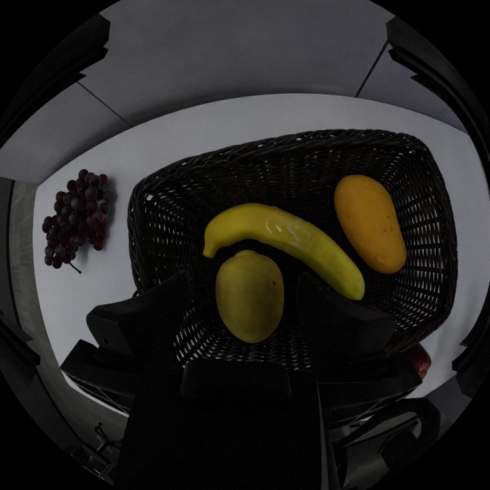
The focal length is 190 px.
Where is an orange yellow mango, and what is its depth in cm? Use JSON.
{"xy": [383, 251], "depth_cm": 14.9}
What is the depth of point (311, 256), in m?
0.162
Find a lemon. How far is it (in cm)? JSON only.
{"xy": [250, 286], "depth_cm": 14.0}
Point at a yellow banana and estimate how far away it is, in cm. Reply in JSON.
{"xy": [326, 264], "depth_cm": 15.9}
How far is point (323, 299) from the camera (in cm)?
8.3
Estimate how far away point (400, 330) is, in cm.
12.5
